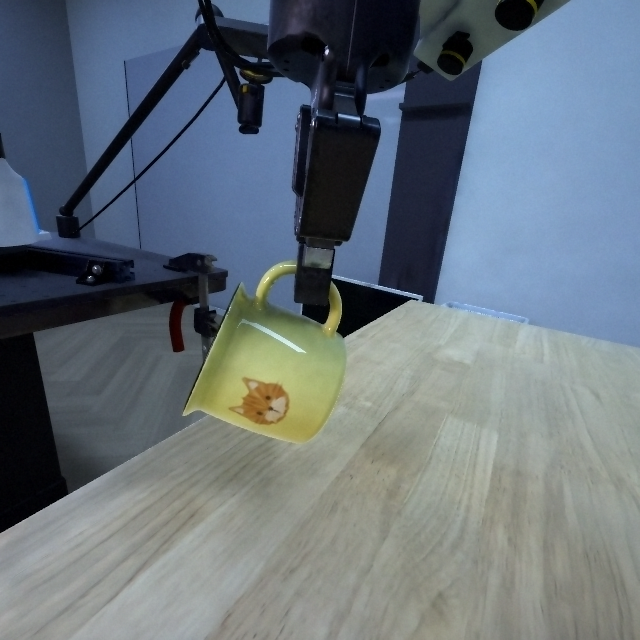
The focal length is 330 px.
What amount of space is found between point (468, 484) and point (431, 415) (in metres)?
0.093

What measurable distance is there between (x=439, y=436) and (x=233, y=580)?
0.700ft

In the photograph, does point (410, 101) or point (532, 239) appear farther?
point (410, 101)

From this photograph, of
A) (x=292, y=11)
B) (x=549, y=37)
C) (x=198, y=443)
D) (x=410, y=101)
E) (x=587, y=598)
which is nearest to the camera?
(x=292, y=11)

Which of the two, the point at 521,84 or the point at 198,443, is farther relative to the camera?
the point at 521,84

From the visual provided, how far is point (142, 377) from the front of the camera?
67.38 inches

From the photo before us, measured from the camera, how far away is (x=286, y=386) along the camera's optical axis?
0.198m

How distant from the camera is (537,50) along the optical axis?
52.53 inches

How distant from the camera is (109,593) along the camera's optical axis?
0.172 meters

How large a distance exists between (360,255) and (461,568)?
5.967 feet

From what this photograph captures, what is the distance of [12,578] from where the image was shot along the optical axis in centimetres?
17.5

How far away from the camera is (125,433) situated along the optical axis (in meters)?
1.304

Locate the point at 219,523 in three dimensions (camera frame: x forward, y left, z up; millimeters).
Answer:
(214, 64, -130)

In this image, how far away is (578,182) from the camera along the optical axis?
135.5 centimetres

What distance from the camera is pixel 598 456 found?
31.1 cm

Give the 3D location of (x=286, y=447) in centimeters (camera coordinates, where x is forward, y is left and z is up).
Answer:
(28.7, 2.9, -10.9)

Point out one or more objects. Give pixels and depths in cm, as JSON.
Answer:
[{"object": "yellow cup", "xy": [246, 386], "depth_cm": 19.4}]

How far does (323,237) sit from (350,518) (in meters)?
0.185
